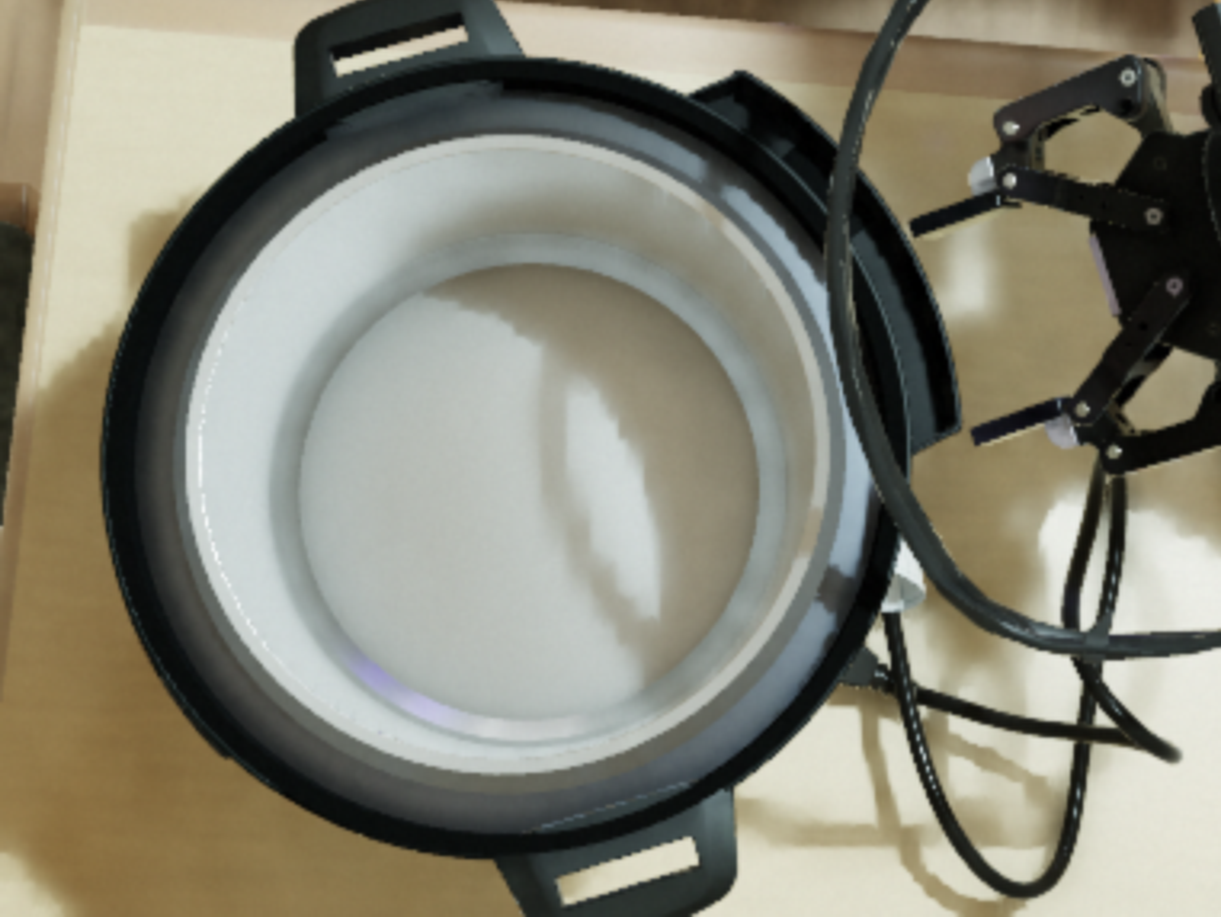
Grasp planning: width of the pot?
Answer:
approximately 0.22 meters
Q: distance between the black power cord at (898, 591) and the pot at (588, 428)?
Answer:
approximately 0.15 meters
